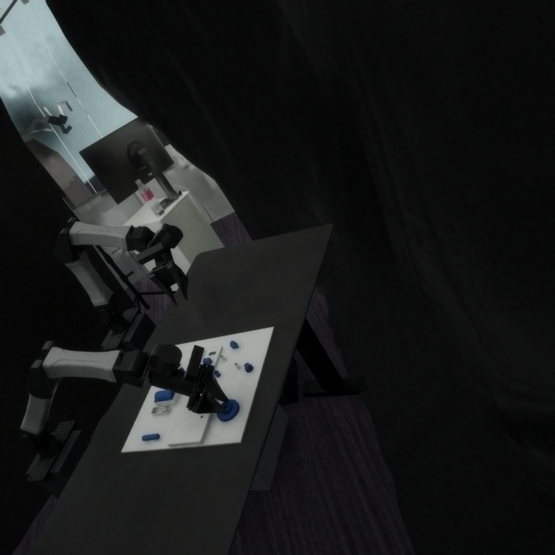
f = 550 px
What's the depth to the spot at [179, 513]? A rough figure will do. Tell me briefly. Answer: Around 1.3 m.
What's the depth to the large blue gear at [230, 408]? A rough figure will do. Tell me briefly. Answer: Around 1.4 m.
What's the depth to the spot at [177, 505]? A rough figure will do. Tell me briefly. Answer: Around 1.3 m.
What's the depth to the spot at [147, 381]? A rough figure will do. Tell me briefly. Answer: Around 1.7 m.
What's the depth to the spot at [219, 368]? A rough figure will do. Tell me briefly. Answer: Around 1.6 m.
What's the depth to the spot at [38, 414]? A rough figure will do. Tell me briefly. Answer: Around 1.5 m.
How far is the spot at [113, 365] from me, looking through this camera? A rough figure will do. Answer in a sentence. Answer: I'd estimate 1.3 m.
Where along the depth axis is the spot at [141, 481], counting from the camera? A rough figure will do. Tell me briefly. Answer: About 1.4 m.
